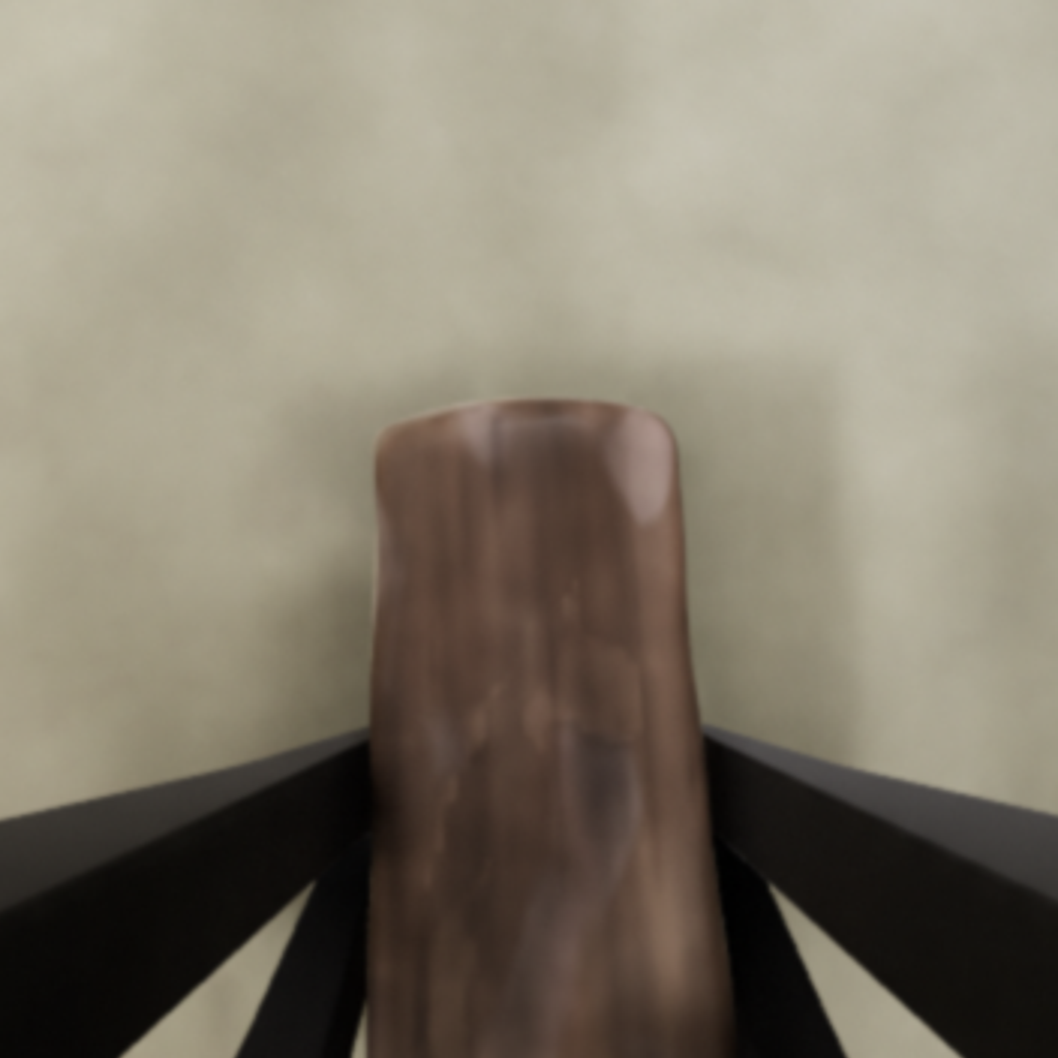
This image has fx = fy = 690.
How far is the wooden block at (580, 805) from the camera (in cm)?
6.6
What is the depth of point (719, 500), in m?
0.107
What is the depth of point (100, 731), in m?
0.098
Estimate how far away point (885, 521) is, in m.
0.108
